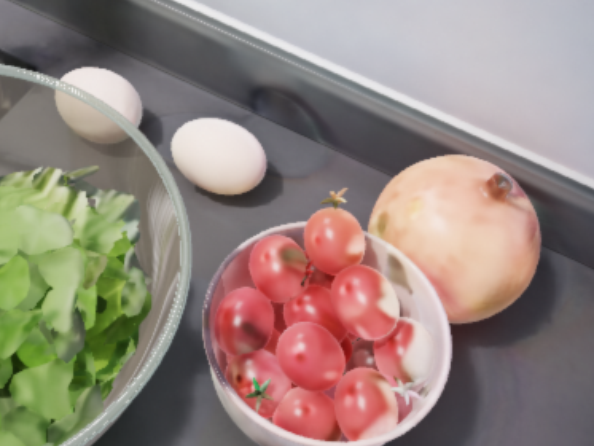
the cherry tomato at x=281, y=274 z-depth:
14.3 in.
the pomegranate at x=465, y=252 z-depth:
15.1 in.
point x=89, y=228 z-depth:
14.0 in.
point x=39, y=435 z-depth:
11.9 in.
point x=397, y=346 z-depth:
14.3 in.
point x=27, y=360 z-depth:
12.4 in.
